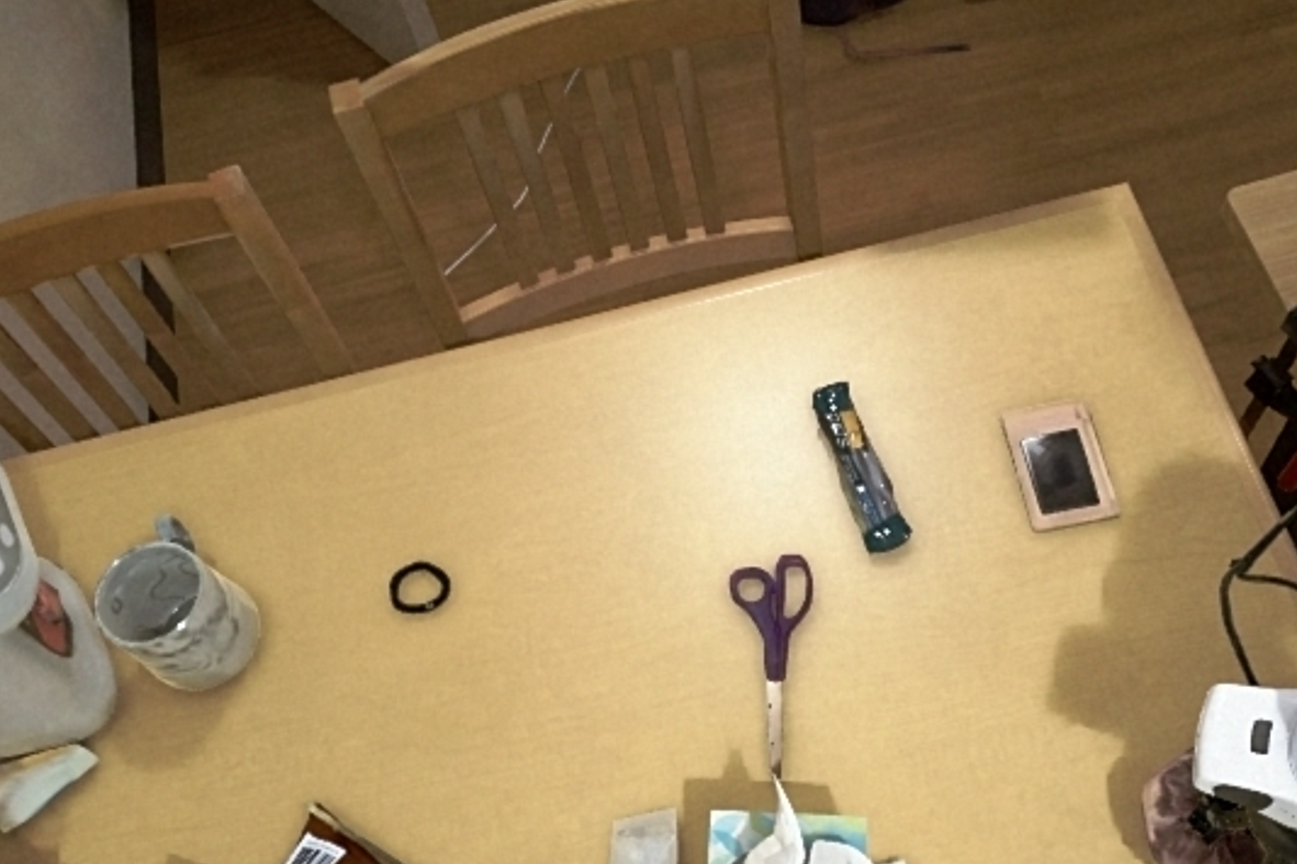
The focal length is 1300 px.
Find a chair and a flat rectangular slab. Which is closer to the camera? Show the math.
Chair: pixel (91, 227), depth ≈ 123.5 cm
Flat rectangular slab: pixel (1081, 497), depth ≈ 111.7 cm
Compare the depths: 111.7 < 123.5
Closer to the camera: flat rectangular slab
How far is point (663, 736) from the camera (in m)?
1.08
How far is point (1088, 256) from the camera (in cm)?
123.2
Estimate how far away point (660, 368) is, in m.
1.22
